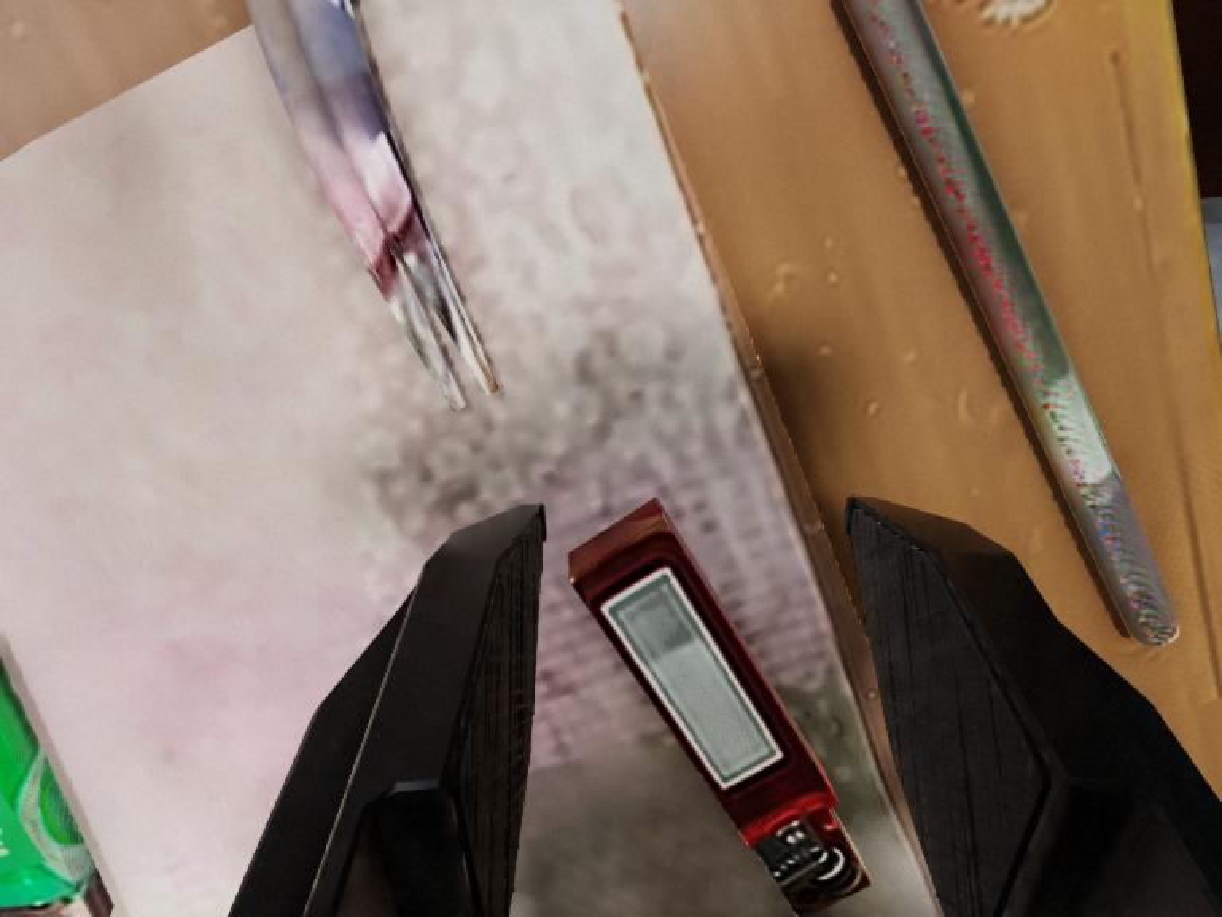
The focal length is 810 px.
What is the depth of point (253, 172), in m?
0.120
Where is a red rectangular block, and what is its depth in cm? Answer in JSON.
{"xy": [739, 718], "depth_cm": 14.1}
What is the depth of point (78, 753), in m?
0.151
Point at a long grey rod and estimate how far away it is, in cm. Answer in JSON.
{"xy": [1003, 298], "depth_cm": 12.4}
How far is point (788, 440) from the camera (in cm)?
13.6
